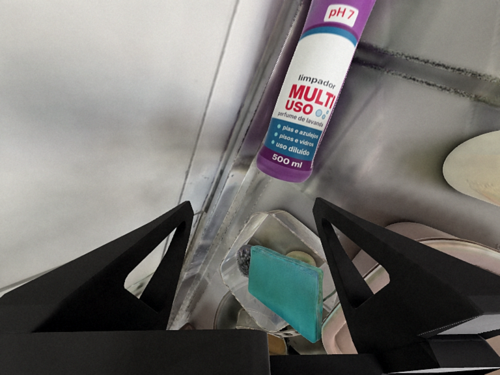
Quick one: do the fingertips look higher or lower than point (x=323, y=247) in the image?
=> In the image, the fingertips appear higher than point (x=323, y=247).
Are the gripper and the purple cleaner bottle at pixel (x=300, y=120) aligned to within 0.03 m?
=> No
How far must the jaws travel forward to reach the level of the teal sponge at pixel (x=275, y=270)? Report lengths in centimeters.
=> Roughly 1.1 cm.
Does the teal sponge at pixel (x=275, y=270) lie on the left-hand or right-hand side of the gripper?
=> Right.
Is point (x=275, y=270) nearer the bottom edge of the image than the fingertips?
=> Yes.
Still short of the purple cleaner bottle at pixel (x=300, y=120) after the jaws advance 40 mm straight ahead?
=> Yes
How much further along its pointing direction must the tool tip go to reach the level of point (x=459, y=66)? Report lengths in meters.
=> Something like 0.072 m.
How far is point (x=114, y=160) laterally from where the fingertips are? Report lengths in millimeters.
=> Estimate: 114 mm to the left.
